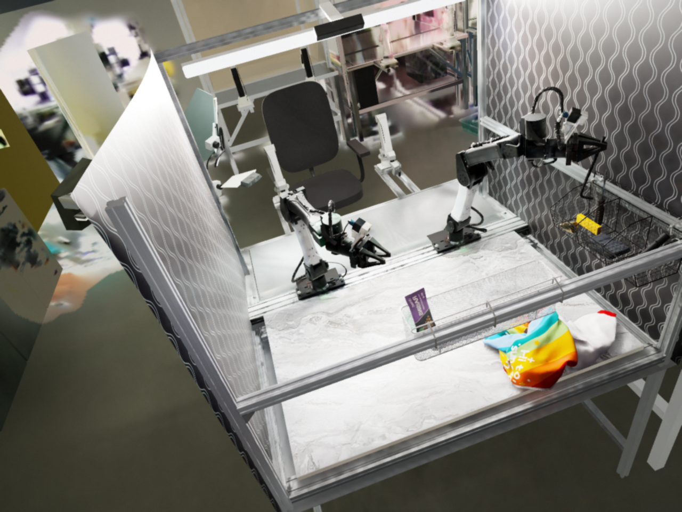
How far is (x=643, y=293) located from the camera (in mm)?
1426

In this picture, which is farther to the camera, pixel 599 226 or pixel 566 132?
pixel 599 226

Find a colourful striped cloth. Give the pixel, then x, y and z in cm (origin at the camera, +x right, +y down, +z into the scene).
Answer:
[545,351], at (59.3, 27.5, 133.8)

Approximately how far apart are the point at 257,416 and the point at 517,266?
0.829 metres

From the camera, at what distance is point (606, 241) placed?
1354mm

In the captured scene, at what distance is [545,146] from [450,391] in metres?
0.768

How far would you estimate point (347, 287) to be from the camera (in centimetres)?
186.7

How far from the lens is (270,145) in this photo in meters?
2.315

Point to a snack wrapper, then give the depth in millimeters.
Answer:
[416, 308], 1139 millimeters

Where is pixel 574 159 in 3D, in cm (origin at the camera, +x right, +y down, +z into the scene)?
(66.7, -27.4, 132.0)

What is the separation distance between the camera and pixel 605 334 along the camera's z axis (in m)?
1.410

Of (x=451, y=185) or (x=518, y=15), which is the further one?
(x=451, y=185)

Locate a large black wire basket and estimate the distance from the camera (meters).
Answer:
(644,211), 1.265 meters

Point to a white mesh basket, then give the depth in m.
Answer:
[407,334], 1.139 m

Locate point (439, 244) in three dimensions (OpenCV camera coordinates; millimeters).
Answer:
(414, -48, 1946)

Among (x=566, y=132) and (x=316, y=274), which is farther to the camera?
(x=316, y=274)

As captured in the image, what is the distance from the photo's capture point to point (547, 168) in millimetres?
1683

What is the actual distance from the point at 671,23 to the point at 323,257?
1.405 m

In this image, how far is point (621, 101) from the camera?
125.0 centimetres

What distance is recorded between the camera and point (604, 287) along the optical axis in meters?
1.597

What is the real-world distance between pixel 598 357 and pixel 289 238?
1388mm
